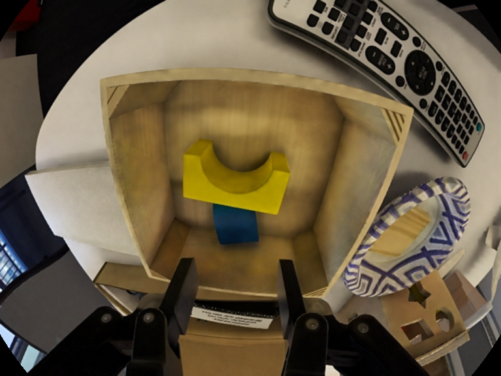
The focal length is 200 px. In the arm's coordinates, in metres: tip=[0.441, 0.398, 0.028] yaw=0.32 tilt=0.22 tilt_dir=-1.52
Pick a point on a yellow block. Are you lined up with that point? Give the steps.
Yellow block: pixel (231, 192)
Spot straight below the gripper: (244, 215)
Offset right in the image ≈ -0.005 m
Offset up in the image ≈ 0.030 m
Image right, in the arm's axes = (cos(yaw), sin(yaw)) = (cos(0.32), sin(0.32)) = (0.949, 0.315)
Image up, in the arm's axes = (-sin(yaw), cos(yaw)) = (-0.315, 0.949)
Move = offset right × image right + offset up × image up = -0.005 × (0.949, 0.315) + 0.030 × (-0.315, 0.949) = (-0.014, 0.027) m
Target = tip + move = (0.441, 0.398) + (-0.014, 0.027) = (0.427, 0.425) m
Length of the move = √((-0.014)² + 0.027²) = 0.030 m
Lined up (within 0.02 m)? 0.030 ≥ 0.02, so no
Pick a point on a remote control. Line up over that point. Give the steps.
Remote control: pixel (419, 78)
Spot straight below the gripper: (244, 215)
Offset right in the image ≈ 0.110 m
Offset up in the image ≈ 0.110 m
Image right, in the arm's axes = (cos(yaw), sin(yaw)) = (cos(0.32), sin(0.32)) = (0.949, 0.315)
Image up, in the arm's axes = (-sin(yaw), cos(yaw)) = (-0.315, 0.949)
Move = offset right × image right + offset up × image up = 0.110 × (0.949, 0.315) + 0.110 × (-0.315, 0.949) = (0.070, 0.139) m
Target = tip + move = (0.441, 0.398) + (0.070, 0.139) = (0.511, 0.537) m
Length of the move = √(0.070² + 0.139²) = 0.156 m
Lined up already (within 0.02 m)? 0.156 ≥ 0.02, so no
